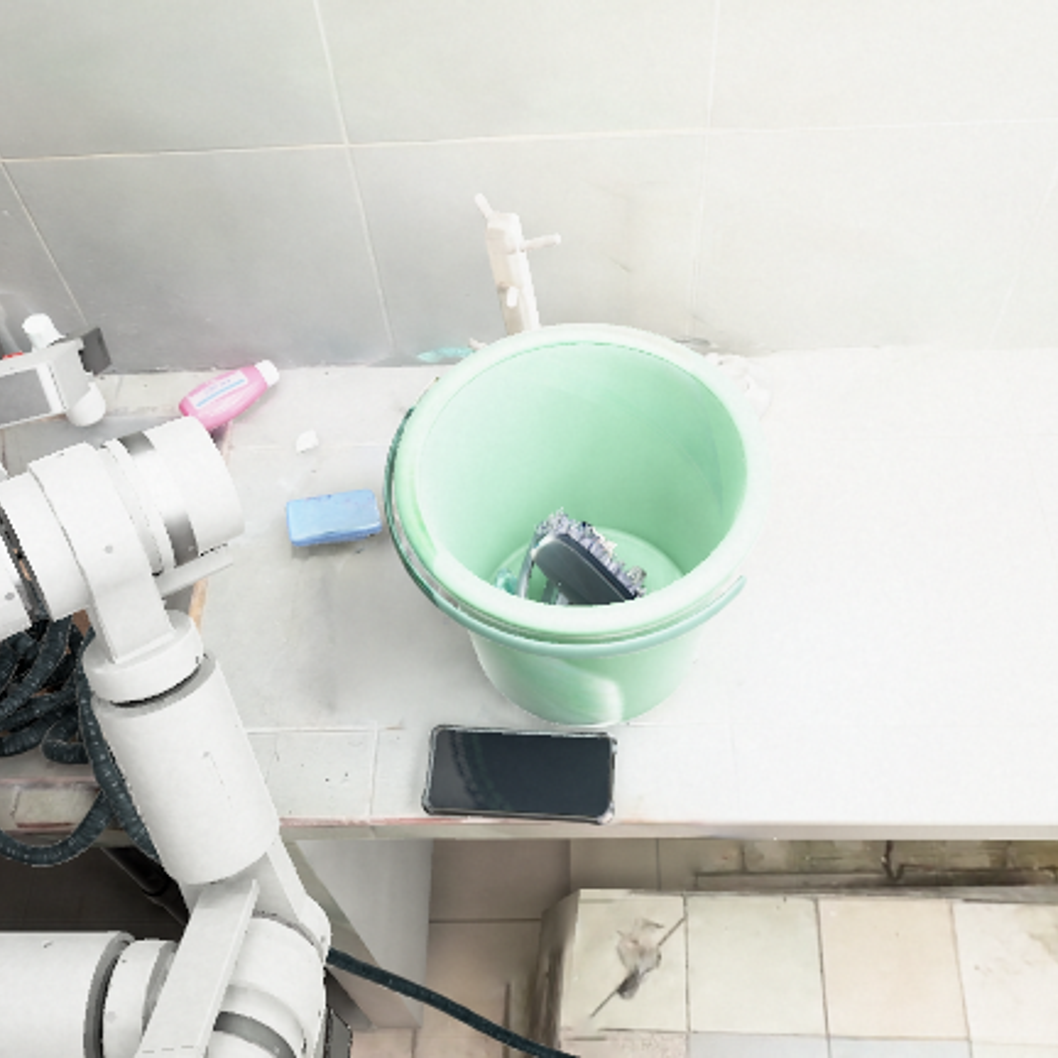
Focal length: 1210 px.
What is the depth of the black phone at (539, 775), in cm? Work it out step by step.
Real size ≈ 17.9 cm
Opposite edges: (426, 770), (614, 779)
Apparent size = √((614 - 426)² + (779 - 770)²) = 188 px
Distance from the camera = focal length × real size / apparent size = 1210 × 17.9 / 188 = 115.2 cm
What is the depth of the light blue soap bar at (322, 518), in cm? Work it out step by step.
Real size ≈ 9.9 cm
Opposite edges: (287, 524), (379, 509)
Apparent size = √((379 - 287)² + (524 - 509)²) = 93 px
Distance from the camera = focal length × real size / apparent size = 1210 × 9.9 / 93 = 128.8 cm
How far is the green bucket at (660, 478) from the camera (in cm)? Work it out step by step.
Real size ≈ 33.0 cm
Opposite edges: (472, 352), (700, 644)
Apparent size = √((700 - 472)² + (644 - 352)²) = 370 px
Distance from the camera = focal length × real size / apparent size = 1210 × 33.0 / 370 = 107.9 cm
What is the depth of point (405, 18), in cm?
105.1
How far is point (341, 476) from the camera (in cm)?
135.9
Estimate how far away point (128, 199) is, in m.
1.227
